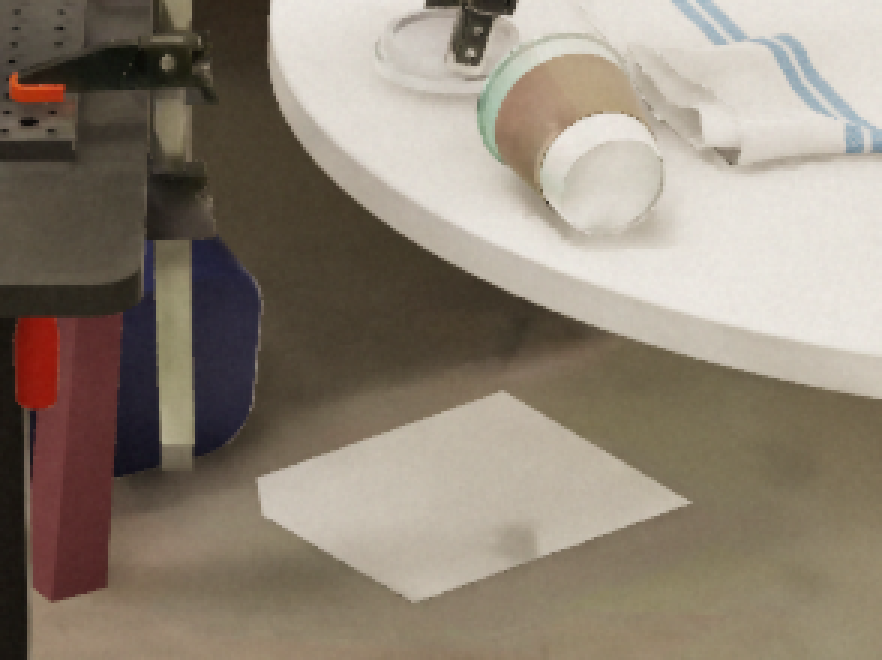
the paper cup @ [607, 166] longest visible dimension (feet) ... 0.4
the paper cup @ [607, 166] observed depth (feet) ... 8.7
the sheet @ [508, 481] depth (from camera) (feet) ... 13.3
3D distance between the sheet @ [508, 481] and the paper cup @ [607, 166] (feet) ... 4.6
